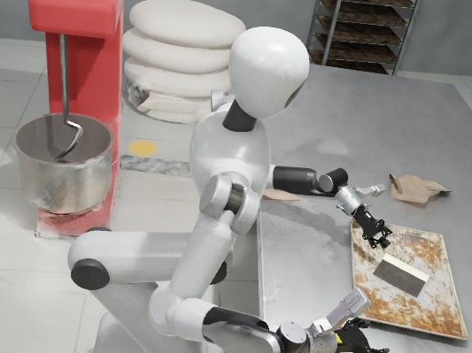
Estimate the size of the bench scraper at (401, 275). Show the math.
True size ≈ 14.6 cm
Opposite edges: (379, 264), (423, 287)
Size in pixels = √((423 - 379)² + (287 - 264)²) = 50 px
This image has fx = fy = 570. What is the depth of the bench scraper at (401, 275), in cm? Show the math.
Depth = focal length × true size / size in pixels = 570 × 14.6 / 50 = 166.4 cm
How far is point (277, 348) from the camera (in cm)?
108.6
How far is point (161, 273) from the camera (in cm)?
165.1
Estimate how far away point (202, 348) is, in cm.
193.1
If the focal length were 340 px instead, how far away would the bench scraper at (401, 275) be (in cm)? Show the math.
Depth = focal length × true size / size in pixels = 340 × 14.6 / 50 = 99.3 cm
